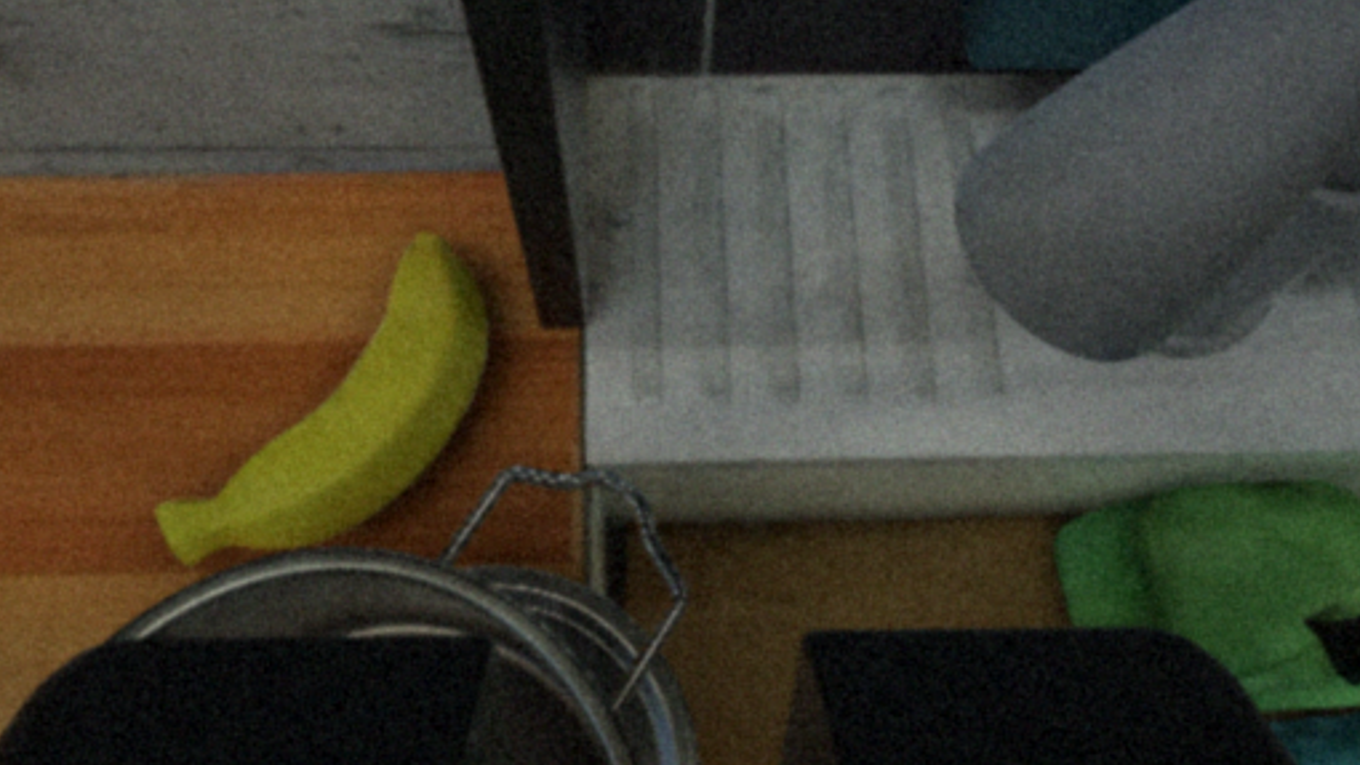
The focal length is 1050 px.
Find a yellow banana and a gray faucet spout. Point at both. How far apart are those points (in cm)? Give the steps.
Yellow banana: at (438, 342), depth ≈ 25.0 cm
Gray faucet spout: at (1305, 35), depth ≈ 10.8 cm
Difference in the image plane ≈ 12.6 cm
Depth difference = 25.0 - 10.8 = 14.2 cm
Straight-line distance = √(difference in the image plane² + depth difference²) = √(12.6² + 14.2²) = 19.0 cm
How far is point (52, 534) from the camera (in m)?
0.26
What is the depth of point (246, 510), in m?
0.24
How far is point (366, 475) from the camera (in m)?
0.24
